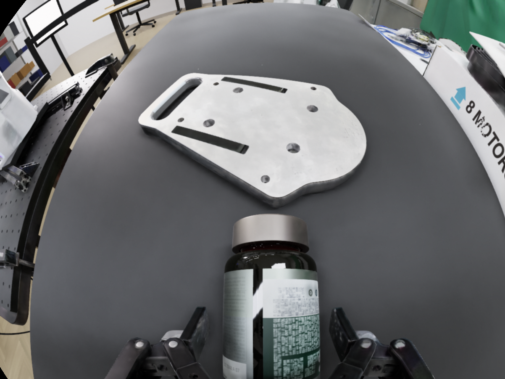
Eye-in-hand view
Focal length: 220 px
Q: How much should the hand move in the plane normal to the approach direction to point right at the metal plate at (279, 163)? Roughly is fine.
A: You'd move 1 centimetre right and 11 centimetres up.
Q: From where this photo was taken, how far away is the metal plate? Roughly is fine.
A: 20 centimetres, roughly.
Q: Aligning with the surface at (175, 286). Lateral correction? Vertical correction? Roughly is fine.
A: Shift 8 centimetres left and 0 centimetres up.
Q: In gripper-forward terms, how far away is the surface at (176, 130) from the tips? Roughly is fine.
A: Roughly 10 centimetres.
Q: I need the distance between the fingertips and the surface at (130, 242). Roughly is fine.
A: About 15 centimetres.
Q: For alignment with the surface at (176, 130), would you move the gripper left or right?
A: I'm going with left.
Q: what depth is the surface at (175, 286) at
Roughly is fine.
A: Approximately 17 centimetres.
